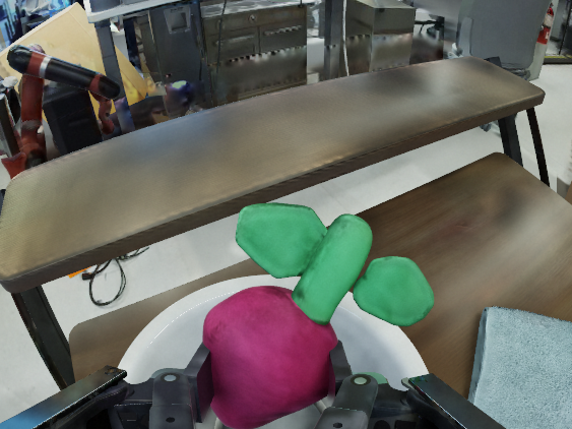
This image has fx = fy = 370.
1. Find the distance between the point at column 357, row 322 and the camera. Reply in plain English.
From the look of it, the point at column 357, row 322 is 24.9 centimeters from the camera.
2. Which lies at the greater depth: the pink plush radish at pixel column 264, row 330 or the point at column 425, row 393? Reply in plain English.
Measured from the camera, the farther of the pink plush radish at pixel column 264, row 330 and the point at column 425, row 393 is the pink plush radish at pixel column 264, row 330.
3. Which is the more distant of the point at column 224, row 202 and the point at column 373, row 278? Reply in plain English.
Between the point at column 224, row 202 and the point at column 373, row 278, the more distant from the lens is the point at column 224, row 202.
4. How far is it from the point at column 357, row 322 over to the pink plush radish at pixel column 264, row 330? Reply in plain English.
distance from the point at column 357, row 322 to the pink plush radish at pixel column 264, row 330 is roughly 13.3 centimeters
5. Depth estimate for the point at column 60, row 93, please. Reply in plain English.
The distance between the lens and the point at column 60, row 93 is 119.6 centimeters.
6. For my depth test, please say which of the point at column 319, row 367 and the point at column 351, row 401 is the farther object. Reply in plain English.
Of the point at column 319, row 367 and the point at column 351, row 401, the more remote from the camera is the point at column 319, row 367.
